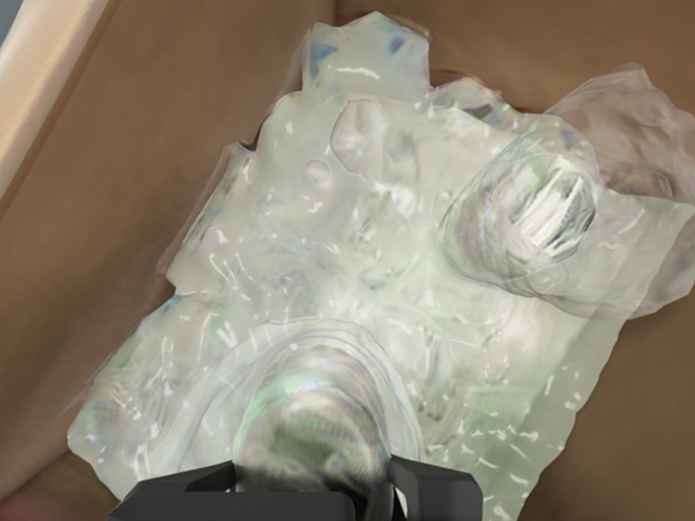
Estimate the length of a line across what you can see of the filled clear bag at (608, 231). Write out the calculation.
True size ≈ 17.0 cm
Edge pixels: (520, 135), (672, 301)
Apparent size = √((672 - 520)² + (301 - 135)²) = 225 px
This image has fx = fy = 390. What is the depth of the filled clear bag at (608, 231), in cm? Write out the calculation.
Depth = focal length × true size / apparent size = 390 × 17.0 / 225 = 29.5 cm
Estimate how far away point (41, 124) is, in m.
0.177
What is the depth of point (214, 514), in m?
0.114
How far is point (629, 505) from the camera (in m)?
0.291
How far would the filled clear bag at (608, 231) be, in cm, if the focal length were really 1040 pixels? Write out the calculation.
Depth = focal length × true size / apparent size = 1040 × 17.0 / 225 = 78.6 cm
